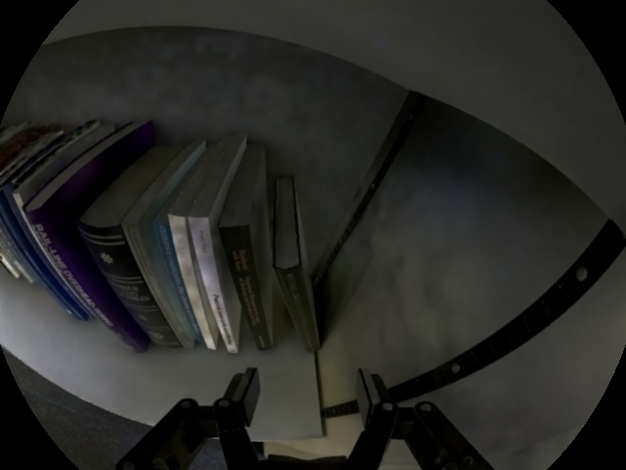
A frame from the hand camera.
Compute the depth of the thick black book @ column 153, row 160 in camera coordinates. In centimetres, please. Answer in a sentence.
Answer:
From the lens, the thick black book @ column 153, row 160 is about 19.3 centimeters away.
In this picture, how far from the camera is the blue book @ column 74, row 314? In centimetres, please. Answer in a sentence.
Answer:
Relative to the camera, the blue book @ column 74, row 314 sits at a depth of 18.9 centimeters.
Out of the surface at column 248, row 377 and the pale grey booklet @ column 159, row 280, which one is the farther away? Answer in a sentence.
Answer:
Between the surface at column 248, row 377 and the pale grey booklet @ column 159, row 280, the more distant from the lens is the pale grey booklet @ column 159, row 280.
